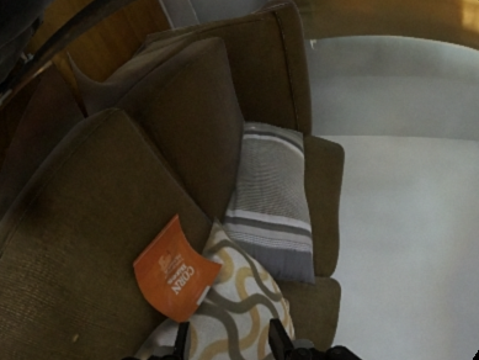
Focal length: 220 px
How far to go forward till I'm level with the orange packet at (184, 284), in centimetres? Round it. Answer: 19 centimeters
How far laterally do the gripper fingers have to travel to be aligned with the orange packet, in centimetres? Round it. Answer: left 6 centimeters
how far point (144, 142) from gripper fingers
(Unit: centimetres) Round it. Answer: 29 centimeters
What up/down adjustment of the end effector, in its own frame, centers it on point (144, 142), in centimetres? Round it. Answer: up 17 centimeters
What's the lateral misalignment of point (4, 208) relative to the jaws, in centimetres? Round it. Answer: left 39 centimeters
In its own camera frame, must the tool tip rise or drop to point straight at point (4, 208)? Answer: up
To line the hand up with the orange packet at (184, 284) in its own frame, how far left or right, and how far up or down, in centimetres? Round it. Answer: left 6 centimeters, down 5 centimeters
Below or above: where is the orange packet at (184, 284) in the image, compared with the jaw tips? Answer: above
